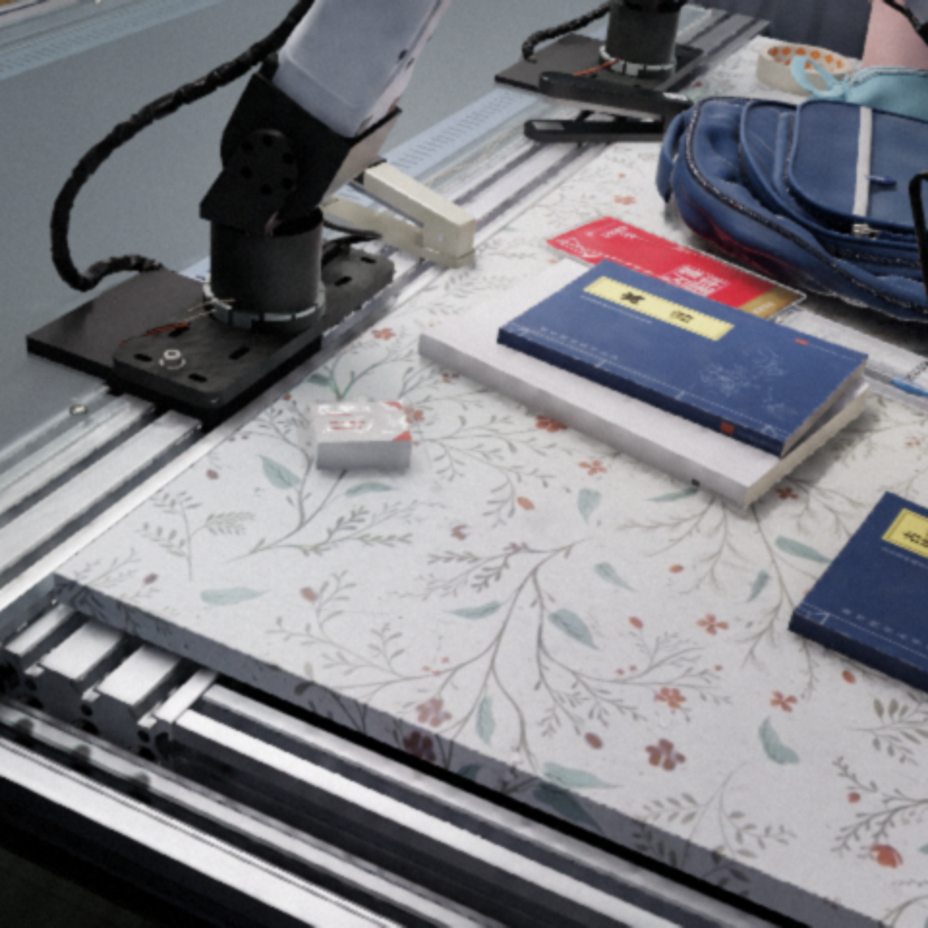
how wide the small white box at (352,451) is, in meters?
0.064 m.

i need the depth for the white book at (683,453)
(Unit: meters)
0.757 m.

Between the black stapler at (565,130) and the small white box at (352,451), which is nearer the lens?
The small white box.

